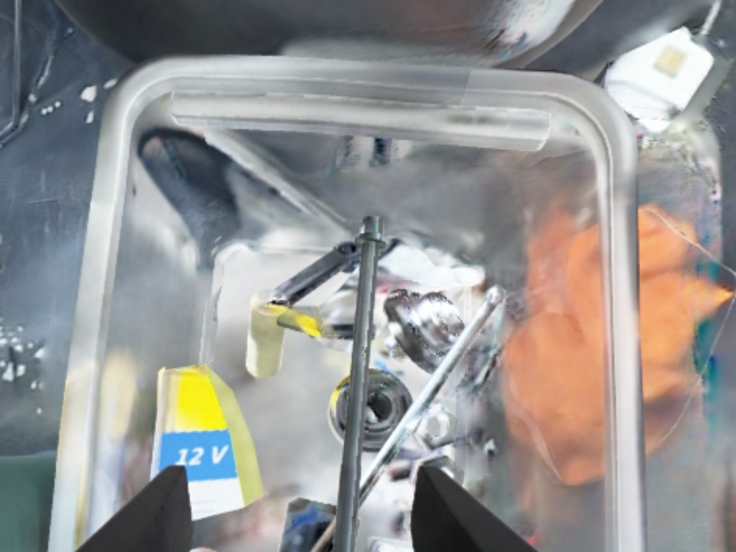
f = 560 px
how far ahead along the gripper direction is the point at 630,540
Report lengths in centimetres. 5.8 cm ahead.
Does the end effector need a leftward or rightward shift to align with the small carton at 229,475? Easy: left.
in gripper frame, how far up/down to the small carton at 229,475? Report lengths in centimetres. The gripper's vertical error to the small carton at 229,475, expressed in its own frame, is 8.4 cm down.
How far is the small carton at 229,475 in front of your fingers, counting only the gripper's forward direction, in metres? The small carton at 229,475 is 0.095 m ahead.
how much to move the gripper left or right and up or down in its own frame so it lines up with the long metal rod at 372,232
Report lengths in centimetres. The gripper should go 3.6 cm to the right and 1.7 cm down.
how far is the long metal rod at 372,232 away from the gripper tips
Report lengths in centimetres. 19.0 cm in a straight line.
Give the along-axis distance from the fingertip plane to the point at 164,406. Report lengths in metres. 0.113 m in the pointing direction.
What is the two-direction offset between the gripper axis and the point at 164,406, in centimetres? The alignment correction needed for the point at 164,406 in the tool frame is 5.2 cm to the left and 6.4 cm down.
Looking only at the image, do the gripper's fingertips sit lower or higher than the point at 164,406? In the image, the gripper's fingertips appear lower than the point at 164,406.
